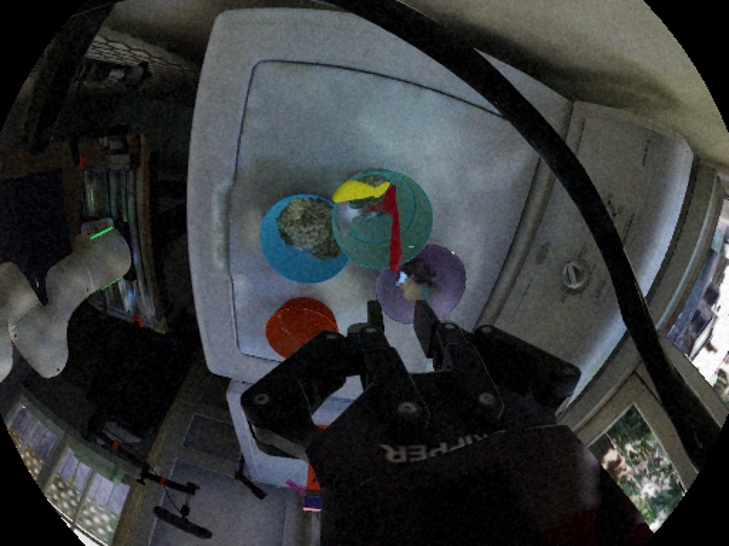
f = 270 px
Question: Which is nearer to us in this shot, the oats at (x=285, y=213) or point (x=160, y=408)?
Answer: The oats at (x=285, y=213)

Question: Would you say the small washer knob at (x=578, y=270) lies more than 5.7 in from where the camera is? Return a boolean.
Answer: True

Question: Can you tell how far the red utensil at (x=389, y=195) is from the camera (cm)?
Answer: 31 cm

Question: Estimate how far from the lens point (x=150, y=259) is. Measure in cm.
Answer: 58 cm

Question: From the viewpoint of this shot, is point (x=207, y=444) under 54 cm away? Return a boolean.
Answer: False

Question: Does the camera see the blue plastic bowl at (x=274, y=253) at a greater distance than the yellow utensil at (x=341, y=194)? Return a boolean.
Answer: True

